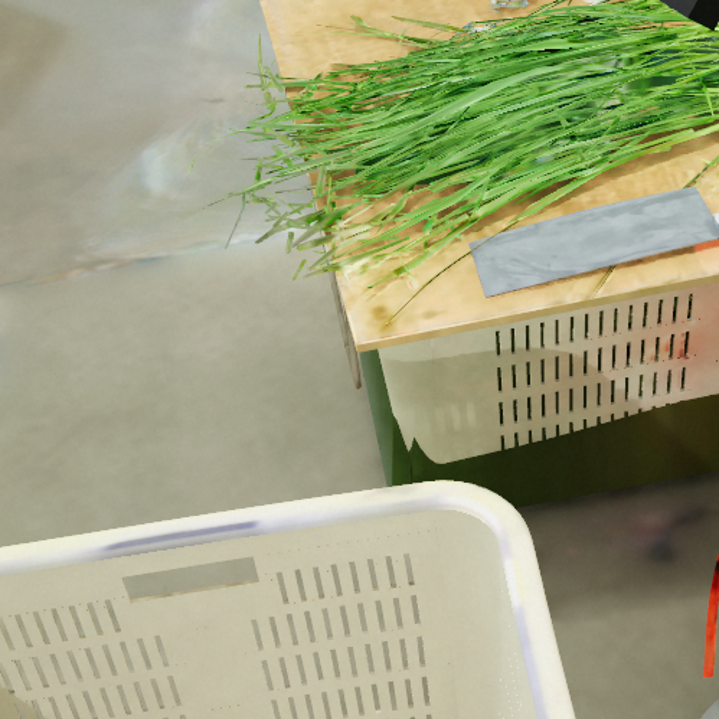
Is the steel cleaver located at (594, 247) farther from the camera than pixel (293, 61), or is it the other way around? -> pixel (293, 61)
Estimate the camera's range to pixel (481, 676). [inches] -> 45.4
Can you tell how far pixel (286, 39) is from the camera? [inches] -> 56.6
Give me the depth of pixel (355, 355). [inches] -> 50.0
Report the depth value at pixel (497, 611). [inches] -> 42.4
How far apart, point to point, are pixel (140, 715) and the steel cleaver located at (594, 247)? [inches] -> 19.4
